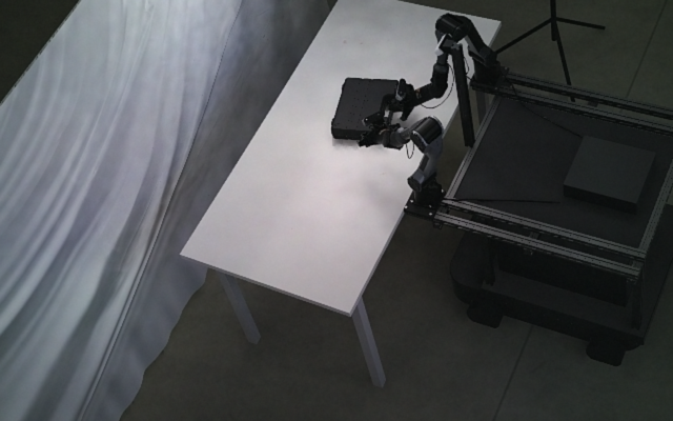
3D distance between the black box at (x=613, y=175) and the spot at pixel (x=530, y=237):
0.36 metres
3D distance between the spot at pixel (x=251, y=251) and the spot at pixel (x=480, y=222):
0.82 metres
3D distance between the spot at pixel (x=384, y=160) and the spot at pixel (x=373, y=45):
0.59 metres
3D distance between the spot at pixel (x=344, y=75) and the spot at pixel (x=317, y=273):
0.92 metres
distance camera to the spot at pixel (x=480, y=222):
4.17 metres
the black box at (x=613, y=175) z-depth:
4.02 metres
